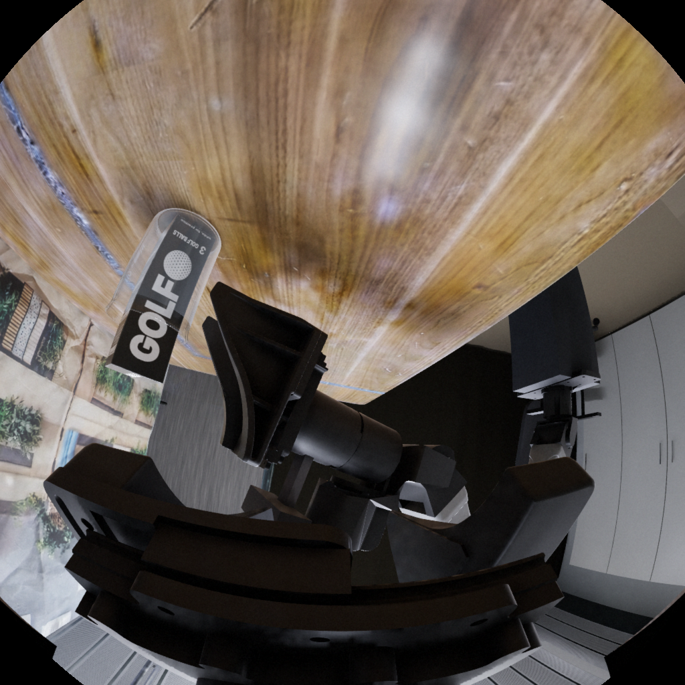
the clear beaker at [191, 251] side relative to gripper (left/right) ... left
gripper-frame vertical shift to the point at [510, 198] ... up by 173 mm
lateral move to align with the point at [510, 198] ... right by 112 mm
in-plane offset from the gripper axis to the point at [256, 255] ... left by 70 mm and up by 133 mm
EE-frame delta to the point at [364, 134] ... right by 19 mm, up by 199 mm and forward by 51 mm
